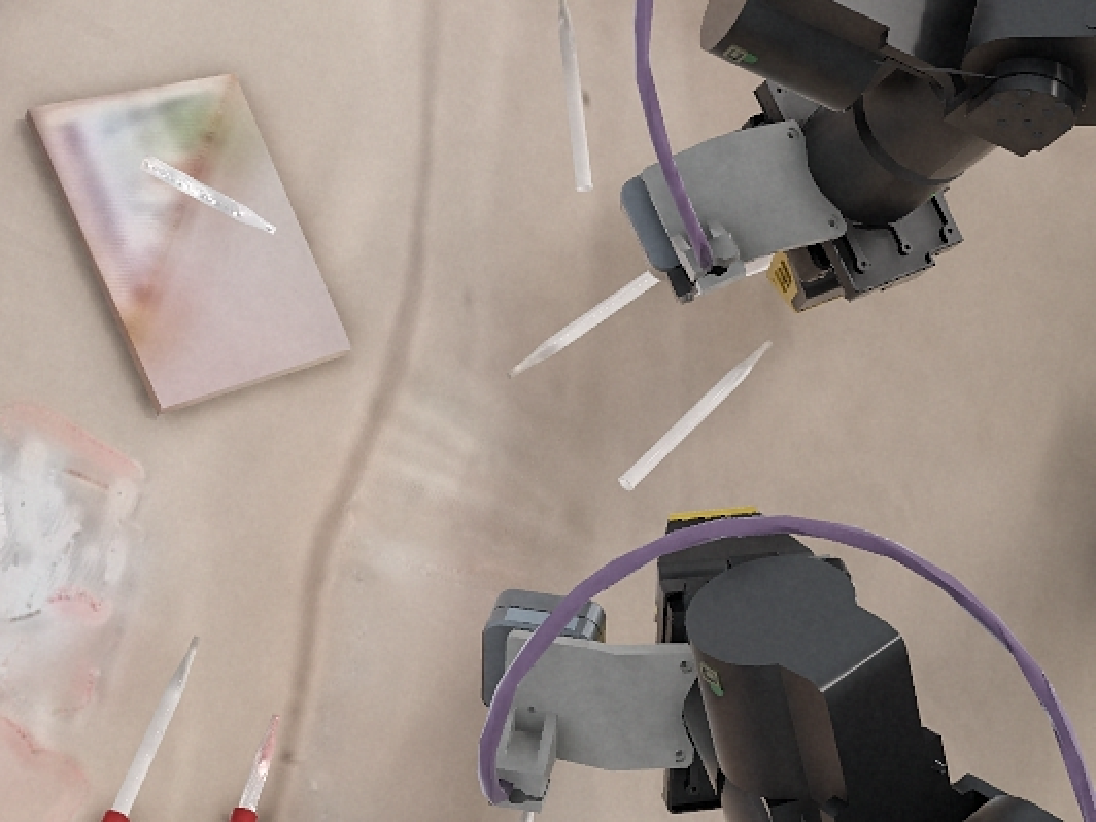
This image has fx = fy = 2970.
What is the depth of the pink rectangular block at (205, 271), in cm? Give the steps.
Actual span ≈ 13.8 cm
Endpoints: (128, 90), (253, 385)
Apparent span = √((253 - 128)² + (385 - 90)²) = 320 px
Depth = focal length · actual span / apparent span = 2970 · 13.8 / 320 = 128.1 cm
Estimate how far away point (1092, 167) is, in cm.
139.4
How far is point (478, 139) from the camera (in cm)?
130.4
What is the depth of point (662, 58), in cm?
134.5
